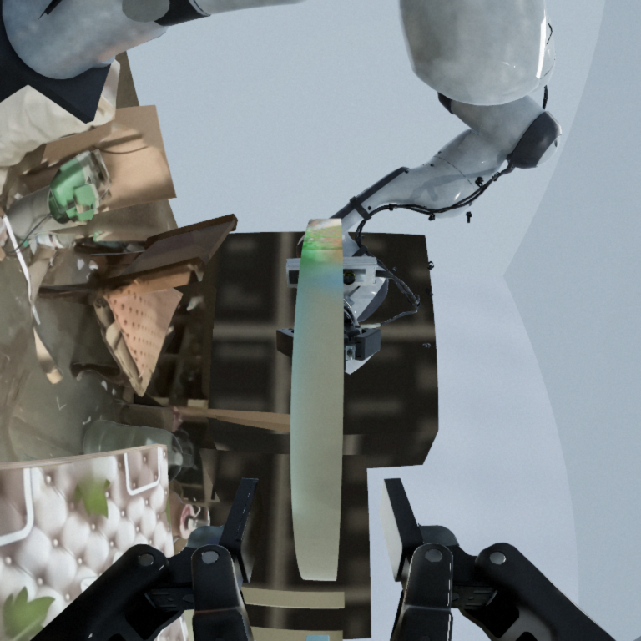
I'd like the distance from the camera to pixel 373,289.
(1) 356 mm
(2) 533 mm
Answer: (2)
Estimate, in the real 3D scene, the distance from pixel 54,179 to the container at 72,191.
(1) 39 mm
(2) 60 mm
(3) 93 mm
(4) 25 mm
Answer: (3)
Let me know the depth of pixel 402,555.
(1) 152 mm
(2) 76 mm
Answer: (2)
